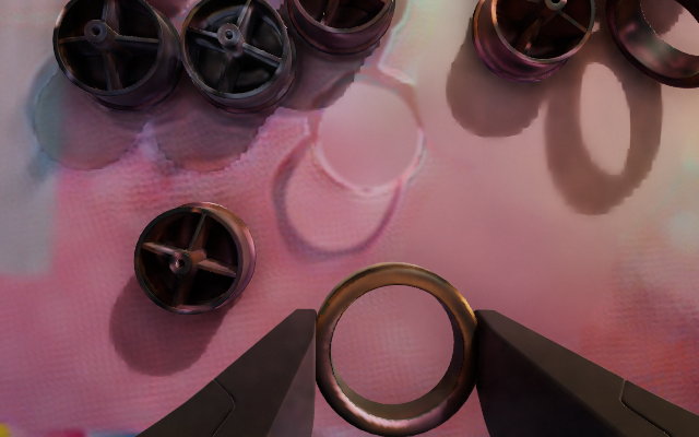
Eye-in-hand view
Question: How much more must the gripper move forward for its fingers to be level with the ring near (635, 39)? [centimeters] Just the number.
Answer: 5.1

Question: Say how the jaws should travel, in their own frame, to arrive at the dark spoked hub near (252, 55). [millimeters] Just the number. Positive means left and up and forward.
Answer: +29, +53, +40

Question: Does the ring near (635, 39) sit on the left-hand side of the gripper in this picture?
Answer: no

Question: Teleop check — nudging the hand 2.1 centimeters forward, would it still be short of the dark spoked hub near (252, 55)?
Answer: yes

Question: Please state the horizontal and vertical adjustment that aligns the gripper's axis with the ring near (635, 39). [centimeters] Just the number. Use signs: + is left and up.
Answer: -7.0, +5.6

